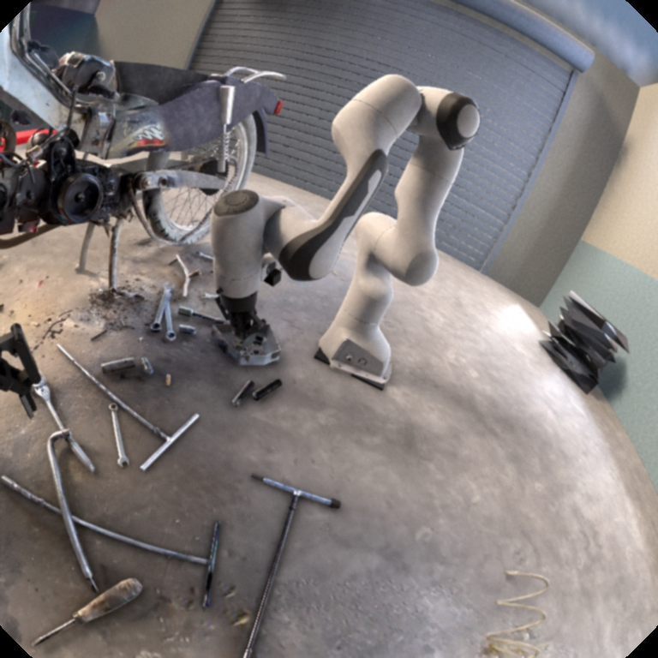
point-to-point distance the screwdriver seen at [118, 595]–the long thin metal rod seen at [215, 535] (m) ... 0.177
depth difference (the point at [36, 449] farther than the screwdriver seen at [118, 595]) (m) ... 0.102
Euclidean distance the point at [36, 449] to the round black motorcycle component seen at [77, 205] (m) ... 0.487
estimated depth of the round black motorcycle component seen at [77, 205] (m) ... 0.455
